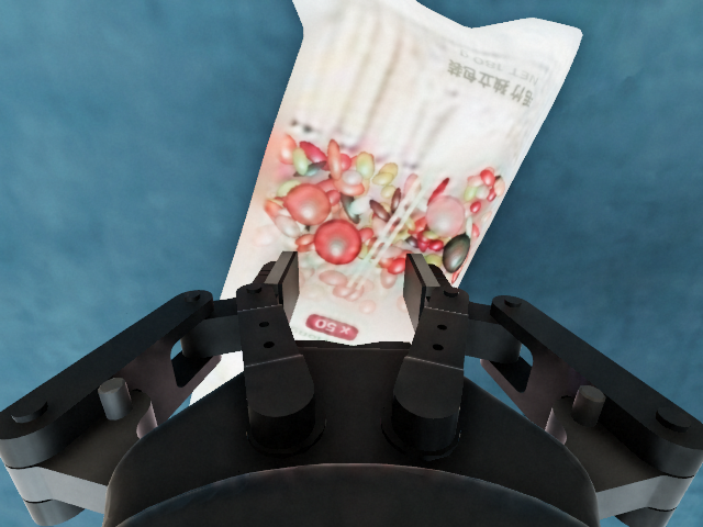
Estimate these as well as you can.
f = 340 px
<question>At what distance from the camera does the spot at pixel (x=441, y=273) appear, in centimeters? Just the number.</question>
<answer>14</answer>
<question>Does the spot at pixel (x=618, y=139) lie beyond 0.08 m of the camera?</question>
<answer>yes</answer>
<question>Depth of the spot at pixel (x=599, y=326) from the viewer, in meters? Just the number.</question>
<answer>0.20</answer>
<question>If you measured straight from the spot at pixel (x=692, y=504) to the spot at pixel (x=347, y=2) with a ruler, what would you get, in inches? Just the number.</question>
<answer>15</answer>
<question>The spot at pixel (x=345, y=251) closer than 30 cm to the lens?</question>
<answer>yes</answer>
